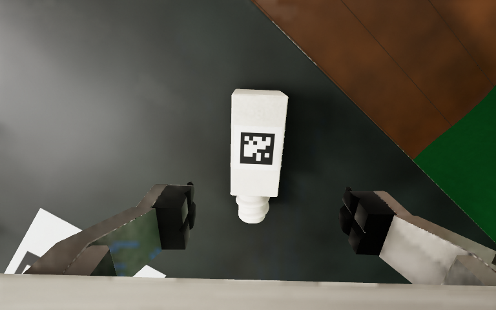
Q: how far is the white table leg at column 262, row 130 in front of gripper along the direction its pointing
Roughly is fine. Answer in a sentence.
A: To be level with the white table leg at column 262, row 130, the gripper must still advance 0.04 m.
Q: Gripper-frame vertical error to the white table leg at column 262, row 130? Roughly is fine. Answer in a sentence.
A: For the arm to point straight at the white table leg at column 262, row 130, its up/down shift in the gripper's own frame is 0.02 m up.
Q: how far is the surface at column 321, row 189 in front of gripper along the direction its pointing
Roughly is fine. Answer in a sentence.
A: To be level with the surface at column 321, row 189, the gripper must still advance 0.07 m.
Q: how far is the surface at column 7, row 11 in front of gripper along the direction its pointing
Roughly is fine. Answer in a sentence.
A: To be level with the surface at column 7, row 11, the gripper must still advance 0.07 m.
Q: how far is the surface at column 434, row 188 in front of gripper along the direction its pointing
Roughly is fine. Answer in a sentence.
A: To be level with the surface at column 434, row 188, the gripper must still advance 0.07 m.
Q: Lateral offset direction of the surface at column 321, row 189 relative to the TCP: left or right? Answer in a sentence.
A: Relative to my fingers, the surface at column 321, row 189 is on my right.
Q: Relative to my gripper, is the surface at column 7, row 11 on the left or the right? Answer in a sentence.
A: Aligning the TCP with the surface at column 7, row 11 requires a shift to the left.
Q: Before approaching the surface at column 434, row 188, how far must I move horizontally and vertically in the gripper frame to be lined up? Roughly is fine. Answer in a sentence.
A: To center the surface at column 434, row 188 on the tool axis, the gripper moves 0.14 m right and 0.04 m down.
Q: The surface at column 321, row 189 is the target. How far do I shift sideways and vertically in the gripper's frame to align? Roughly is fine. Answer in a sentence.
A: In the gripper's frame, pointing the fingers straight at the surface at column 321, row 189 calls for a shift of 0.05 m right and 0.04 m down.
